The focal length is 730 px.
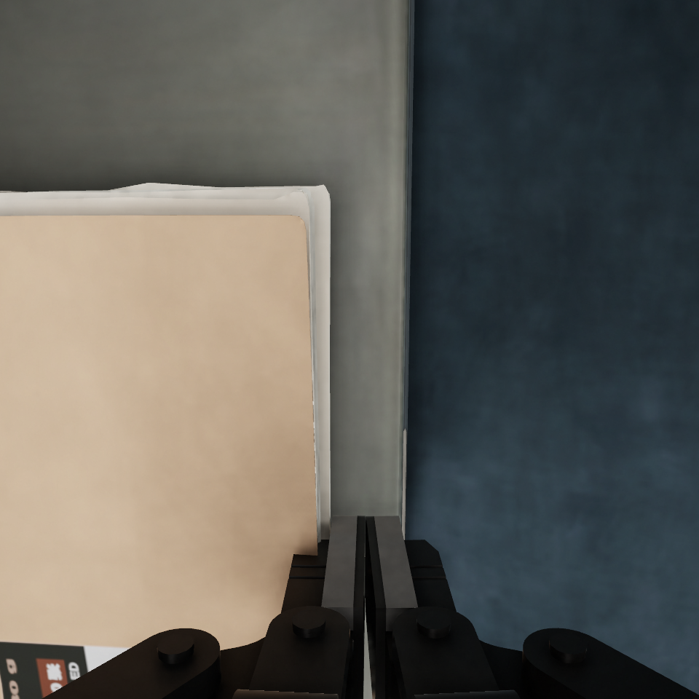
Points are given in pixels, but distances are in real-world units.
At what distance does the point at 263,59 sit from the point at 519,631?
0.15 meters

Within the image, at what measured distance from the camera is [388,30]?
148 millimetres

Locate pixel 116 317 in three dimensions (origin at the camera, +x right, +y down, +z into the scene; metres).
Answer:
(-0.043, -0.006, 0.135)

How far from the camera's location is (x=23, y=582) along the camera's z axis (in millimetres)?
149

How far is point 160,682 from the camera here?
0.10 meters

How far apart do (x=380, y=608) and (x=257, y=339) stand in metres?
0.05

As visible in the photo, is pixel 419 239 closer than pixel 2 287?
No

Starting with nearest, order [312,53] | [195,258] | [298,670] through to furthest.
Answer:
[298,670] → [195,258] → [312,53]

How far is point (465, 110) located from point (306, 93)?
3.6 centimetres

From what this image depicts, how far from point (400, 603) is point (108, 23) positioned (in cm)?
13.2

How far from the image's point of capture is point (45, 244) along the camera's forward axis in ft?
0.44

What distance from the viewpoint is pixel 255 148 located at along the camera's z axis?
15.7 centimetres

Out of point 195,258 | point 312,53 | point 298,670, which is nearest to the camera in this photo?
point 298,670

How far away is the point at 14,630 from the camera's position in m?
0.15

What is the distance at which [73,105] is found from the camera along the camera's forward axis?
0.533 feet

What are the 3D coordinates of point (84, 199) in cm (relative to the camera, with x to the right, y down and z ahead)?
(-5.0, -2.8, 14.0)

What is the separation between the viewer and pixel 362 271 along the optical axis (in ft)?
0.52

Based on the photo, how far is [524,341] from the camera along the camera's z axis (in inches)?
6.72

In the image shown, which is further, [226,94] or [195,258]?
[226,94]

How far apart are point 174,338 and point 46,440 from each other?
34mm

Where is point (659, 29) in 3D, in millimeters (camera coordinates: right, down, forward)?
(65, -67, 154)

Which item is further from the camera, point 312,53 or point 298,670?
point 312,53

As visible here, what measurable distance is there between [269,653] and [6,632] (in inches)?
3.20
